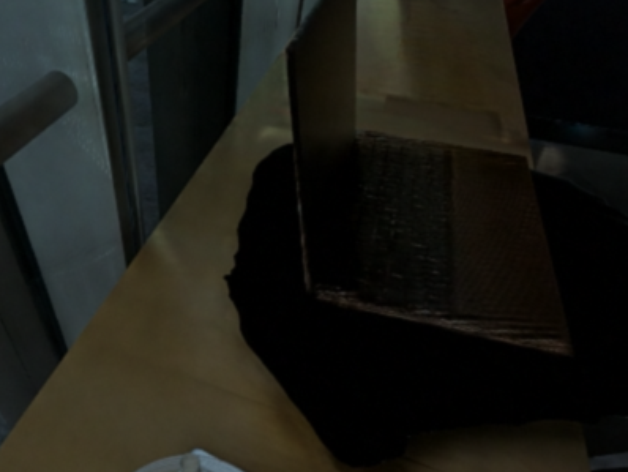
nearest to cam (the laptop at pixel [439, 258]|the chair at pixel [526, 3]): laptop
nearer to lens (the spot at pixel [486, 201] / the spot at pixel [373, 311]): spot at pixel [373, 311]
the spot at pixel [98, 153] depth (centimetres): 48.6
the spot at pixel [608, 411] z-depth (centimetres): 42.8
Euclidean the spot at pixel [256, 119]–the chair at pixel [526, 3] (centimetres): 121.7
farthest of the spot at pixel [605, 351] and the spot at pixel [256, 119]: spot at pixel [256, 119]
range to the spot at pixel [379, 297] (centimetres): 45.4
